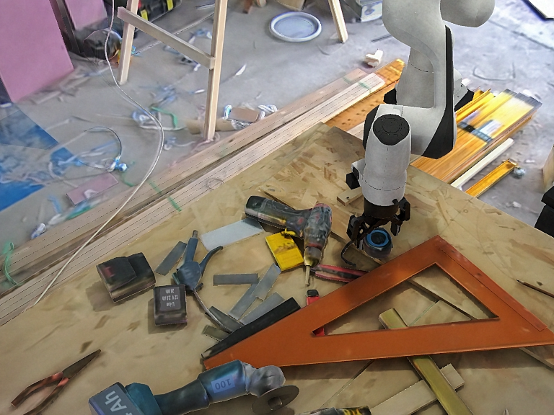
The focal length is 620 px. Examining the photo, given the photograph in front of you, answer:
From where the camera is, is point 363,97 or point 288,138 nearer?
point 288,138

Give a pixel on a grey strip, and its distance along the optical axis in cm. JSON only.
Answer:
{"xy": [223, 318], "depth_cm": 134.0}

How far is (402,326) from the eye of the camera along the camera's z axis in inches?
50.75

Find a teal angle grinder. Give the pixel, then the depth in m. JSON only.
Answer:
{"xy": [239, 381], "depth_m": 1.168}

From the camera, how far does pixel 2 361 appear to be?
1.273m

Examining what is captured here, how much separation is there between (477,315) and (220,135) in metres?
1.855

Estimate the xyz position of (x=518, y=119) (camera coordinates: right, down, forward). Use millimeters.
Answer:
(1106, -402, 2863)

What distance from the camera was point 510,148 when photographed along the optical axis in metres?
2.883

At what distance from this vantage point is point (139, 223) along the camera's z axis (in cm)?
250.8

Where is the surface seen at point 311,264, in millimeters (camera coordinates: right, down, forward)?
(77, 128, 1407)

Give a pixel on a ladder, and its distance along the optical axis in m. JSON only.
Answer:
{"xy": [213, 86], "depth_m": 2.775}

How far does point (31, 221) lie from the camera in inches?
101.96

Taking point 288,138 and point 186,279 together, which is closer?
point 186,279

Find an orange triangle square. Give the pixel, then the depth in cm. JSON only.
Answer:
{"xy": [483, 335], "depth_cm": 126.1}

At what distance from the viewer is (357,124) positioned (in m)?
2.978

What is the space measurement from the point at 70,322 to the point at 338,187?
71.2 cm

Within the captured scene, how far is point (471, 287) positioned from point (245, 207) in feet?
1.793

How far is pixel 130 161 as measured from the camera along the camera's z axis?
283.0 cm

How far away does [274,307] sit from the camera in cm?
135.8

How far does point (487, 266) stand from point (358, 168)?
0.384 m

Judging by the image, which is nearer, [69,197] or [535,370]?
[535,370]
